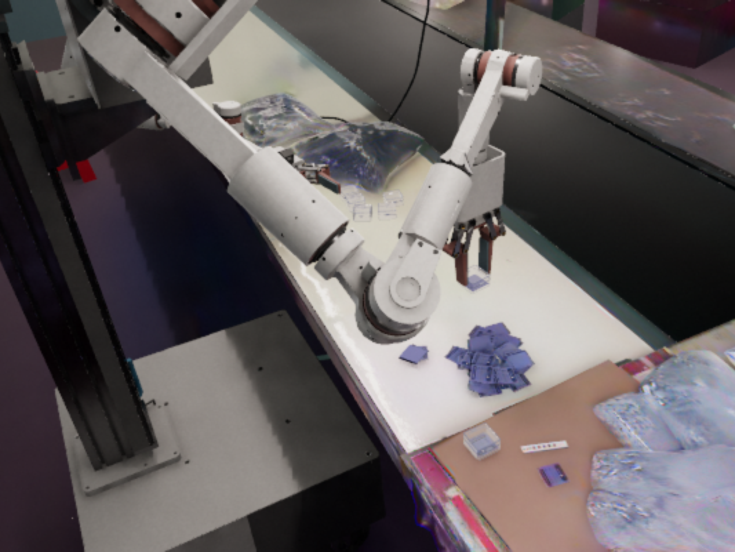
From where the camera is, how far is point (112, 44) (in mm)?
741

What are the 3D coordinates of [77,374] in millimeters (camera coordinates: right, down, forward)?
(-522, 178, 1343)

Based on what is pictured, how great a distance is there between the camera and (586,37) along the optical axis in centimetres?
231.4

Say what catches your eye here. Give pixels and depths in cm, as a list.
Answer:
- brown cardboard sheet [537,509]: 87.8 cm
- clear plastic box [487,446]: 93.9 cm
- flattened printed carton [459,508]: 89.5 cm

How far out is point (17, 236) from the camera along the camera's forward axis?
3.839ft

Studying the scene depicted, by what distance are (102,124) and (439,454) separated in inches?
27.26

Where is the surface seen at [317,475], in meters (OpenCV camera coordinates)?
(-0.097, 0.389, 1.433)

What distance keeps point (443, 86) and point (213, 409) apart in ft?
3.640

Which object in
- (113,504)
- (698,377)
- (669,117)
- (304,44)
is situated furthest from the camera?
(304,44)

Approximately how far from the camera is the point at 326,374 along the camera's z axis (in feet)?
5.463

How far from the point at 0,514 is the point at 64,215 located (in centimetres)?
114.6

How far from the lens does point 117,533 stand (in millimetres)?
1364

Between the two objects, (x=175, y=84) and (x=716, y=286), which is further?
(x=716, y=286)

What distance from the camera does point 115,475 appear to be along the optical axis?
145.8 cm

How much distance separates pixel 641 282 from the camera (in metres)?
1.272

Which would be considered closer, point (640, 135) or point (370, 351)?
point (370, 351)

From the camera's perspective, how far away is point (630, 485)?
2.883ft

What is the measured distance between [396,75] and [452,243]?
1.251 m
